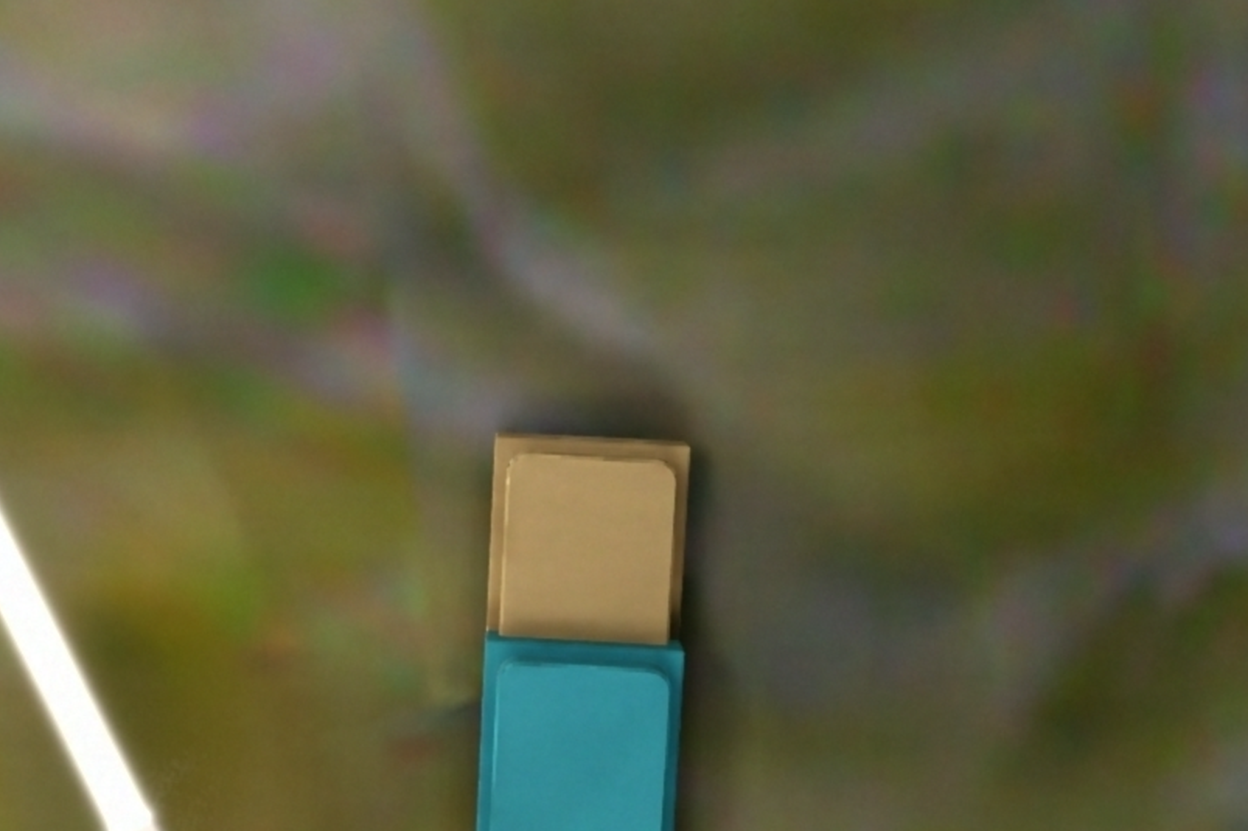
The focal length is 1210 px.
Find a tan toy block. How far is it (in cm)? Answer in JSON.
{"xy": [583, 536], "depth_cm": 9.7}
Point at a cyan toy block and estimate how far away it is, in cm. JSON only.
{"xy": [547, 743], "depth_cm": 9.5}
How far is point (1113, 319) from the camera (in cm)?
9.9
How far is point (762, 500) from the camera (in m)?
0.101
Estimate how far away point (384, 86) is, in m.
0.100
